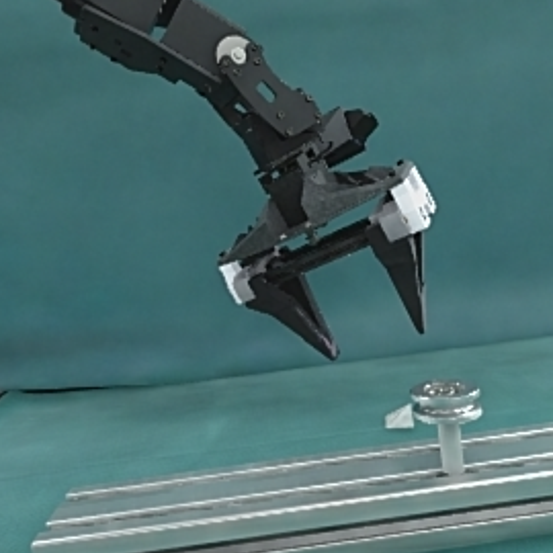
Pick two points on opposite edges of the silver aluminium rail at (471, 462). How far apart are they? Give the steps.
Actual size ~ 7.5 cm
Edge pixels: (460, 379), (483, 544)
Size in pixels = sqrt((483 - 460)**2 + (544 - 379)**2) = 167 px
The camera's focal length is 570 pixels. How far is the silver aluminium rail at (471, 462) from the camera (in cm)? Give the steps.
Distance = focal length * actual size / size in pixels = 570 * 7.5 / 167 = 25.6 cm
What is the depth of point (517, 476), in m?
0.265
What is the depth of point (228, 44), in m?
0.357
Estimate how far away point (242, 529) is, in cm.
26.2
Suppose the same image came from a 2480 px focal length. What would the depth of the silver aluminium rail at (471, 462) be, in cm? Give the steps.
Distance = focal length * actual size / size in pixels = 2480 * 7.5 / 167 = 111.4 cm
